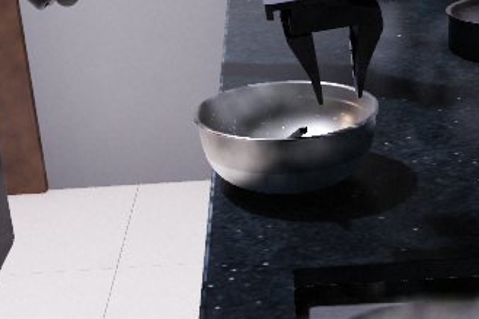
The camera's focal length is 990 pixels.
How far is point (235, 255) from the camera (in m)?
0.841
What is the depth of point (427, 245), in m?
0.838
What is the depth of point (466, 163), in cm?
100.1
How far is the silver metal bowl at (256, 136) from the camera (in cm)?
93.8
